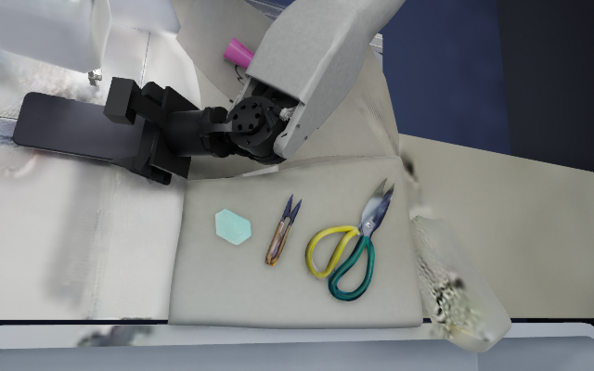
**The pink cone near (238, 48) and the surface at (111, 161): which of them is farther from the lens? Reply in plain English.**
Looking at the pink cone near (238, 48) and the surface at (111, 161), the one further back is the pink cone near (238, 48).

**What's the camera depth reading for the orange snips near (280, 248), in cm? Reply in plain English.**
The orange snips near (280, 248) appears at a camera distance of 52.2 centimeters.

**Checking: how far is the surface at (469, 275) from my camera right now, in cm? Reply in plain English.**
The range from the camera to the surface at (469, 275) is 65.8 centimeters.

**Along the viewing direction, how far away is the surface at (142, 155), in cm? Reply in plain English.**
Along the camera's viewing axis, the surface at (142, 155) is 42.7 centimeters out.

